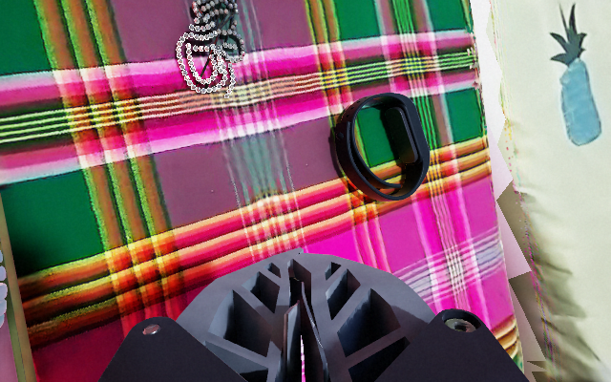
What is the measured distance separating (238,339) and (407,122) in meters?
0.180

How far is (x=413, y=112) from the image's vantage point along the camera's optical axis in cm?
23.3

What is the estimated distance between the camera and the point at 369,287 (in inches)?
3.38

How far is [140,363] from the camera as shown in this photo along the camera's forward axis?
0.054 meters

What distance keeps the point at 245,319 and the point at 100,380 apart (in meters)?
0.035

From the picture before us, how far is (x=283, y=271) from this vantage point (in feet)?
0.326

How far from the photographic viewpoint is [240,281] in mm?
92

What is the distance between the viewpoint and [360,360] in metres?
0.064

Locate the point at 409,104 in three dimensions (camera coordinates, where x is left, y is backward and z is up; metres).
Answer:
(-0.062, -0.232, 0.052)

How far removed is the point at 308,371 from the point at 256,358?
0.017 meters

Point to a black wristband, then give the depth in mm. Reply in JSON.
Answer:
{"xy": [410, 156], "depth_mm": 239}

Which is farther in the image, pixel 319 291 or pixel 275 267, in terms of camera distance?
pixel 275 267

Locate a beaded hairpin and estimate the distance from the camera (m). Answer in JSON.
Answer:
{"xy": [217, 31], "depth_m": 0.190}

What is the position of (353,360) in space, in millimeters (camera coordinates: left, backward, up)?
(-8, -64, -28)

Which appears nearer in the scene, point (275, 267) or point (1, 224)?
point (275, 267)

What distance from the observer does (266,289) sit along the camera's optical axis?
0.317 ft

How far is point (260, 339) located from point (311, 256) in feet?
0.129

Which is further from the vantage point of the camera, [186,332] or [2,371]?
[2,371]

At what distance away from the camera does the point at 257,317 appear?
0.256ft
